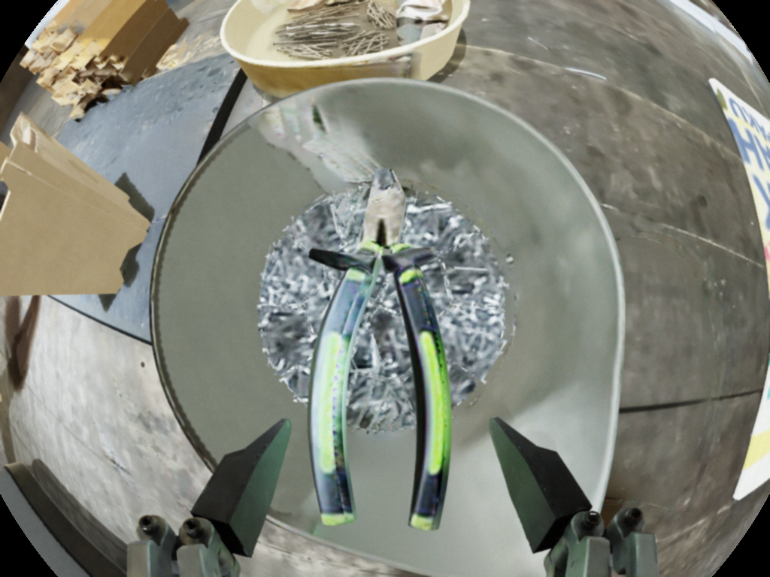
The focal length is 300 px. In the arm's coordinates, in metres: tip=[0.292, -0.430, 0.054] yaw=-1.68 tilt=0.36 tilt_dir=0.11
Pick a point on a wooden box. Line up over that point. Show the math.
Wooden box: pixel (53, 226)
Where the gripper would land: (397, 388)
Offset right in the image ~ -0.244 m
Offset up in the image ~ 0.098 m
Image right, in the arm's axes = (cos(yaw), sin(yaw)) = (cos(-1.68), sin(-1.68)) = (-0.109, -0.994)
Image up, in the arm's axes = (-sin(yaw), cos(yaw)) = (0.994, -0.109)
Move = offset right * image right + offset up * image up = -0.244 * (-0.109, -0.994) + 0.098 * (0.994, -0.109) = (0.124, 0.232) m
New position = tip + move = (0.292, -0.430) + (0.124, 0.232) = (0.416, -0.198) m
Distance to move = sqrt(0.124**2 + 0.232**2) = 0.263 m
Lined up already (within 0.02 m)? 0.263 >= 0.02, so no
